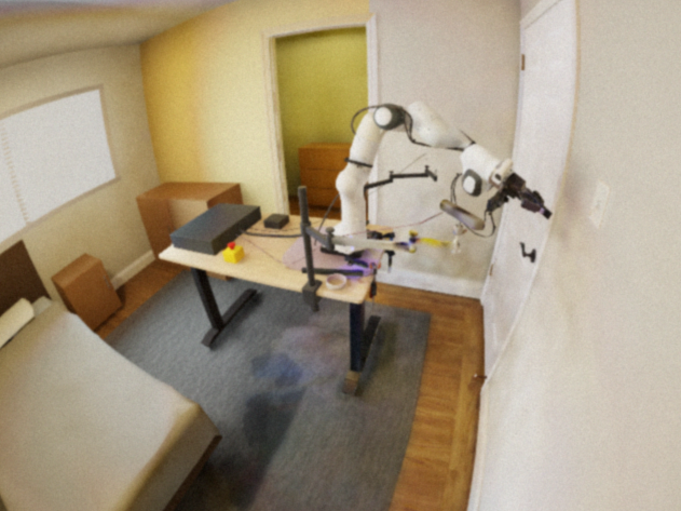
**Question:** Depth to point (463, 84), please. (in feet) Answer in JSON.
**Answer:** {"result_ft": 5.1}

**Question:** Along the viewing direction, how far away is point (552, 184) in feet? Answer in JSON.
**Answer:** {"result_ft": 3.2}

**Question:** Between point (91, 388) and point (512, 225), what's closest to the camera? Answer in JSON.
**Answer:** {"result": "point (91, 388)"}

